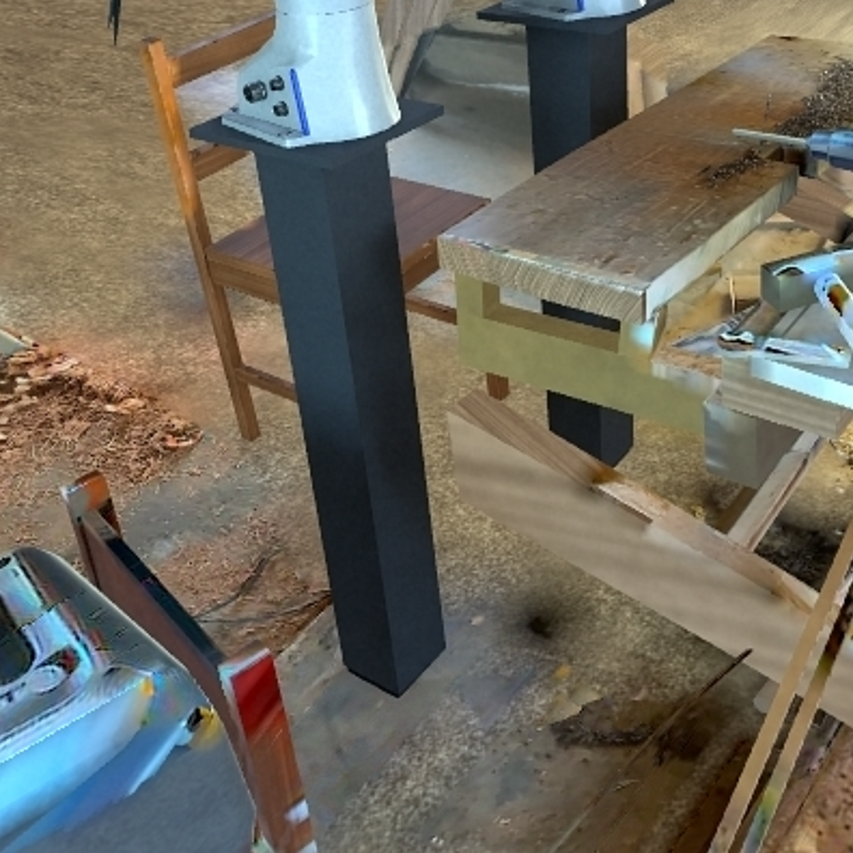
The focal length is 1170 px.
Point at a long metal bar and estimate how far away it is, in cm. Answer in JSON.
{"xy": [800, 287], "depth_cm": 102.0}
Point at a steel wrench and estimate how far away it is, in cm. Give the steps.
Pixel: (748, 343)
Edge pixels: (717, 341), (850, 354)
Size in the image = √((850 - 717)² + (354 - 341)²) = 134 px
Actual size ≈ 10.8 cm
Distance = focal length × actual size / size in the image = 1170 × 10.8 / 134 = 94.3 cm
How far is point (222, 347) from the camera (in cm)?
226.0
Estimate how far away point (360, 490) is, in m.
1.579
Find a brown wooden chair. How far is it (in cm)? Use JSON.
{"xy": [246, 259], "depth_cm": 207.7}
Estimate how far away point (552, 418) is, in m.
2.143
